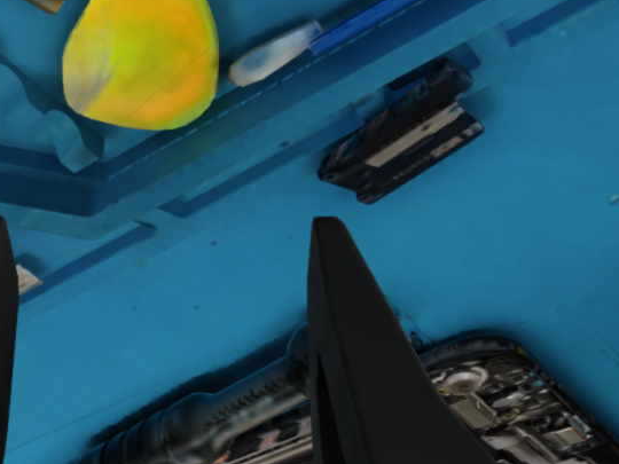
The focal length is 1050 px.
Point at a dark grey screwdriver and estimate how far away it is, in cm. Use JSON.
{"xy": [205, 441], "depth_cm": 20.4}
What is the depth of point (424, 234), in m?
0.183
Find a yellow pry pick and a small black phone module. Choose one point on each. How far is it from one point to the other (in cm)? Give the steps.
Yellow pry pick: pixel (149, 29), depth: about 14.5 cm
Small black phone module: pixel (432, 120), depth: about 15.3 cm
Offset in the image plane: about 4.2 cm
Depth offset = 15.3 - 14.5 = 0.8 cm
Distance = sqrt(offset in the image plane^2 + depth offset^2) = sqrt(4.2^2 + 0.8^2) = 4.3 cm
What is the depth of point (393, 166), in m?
0.162
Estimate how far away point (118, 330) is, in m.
0.201
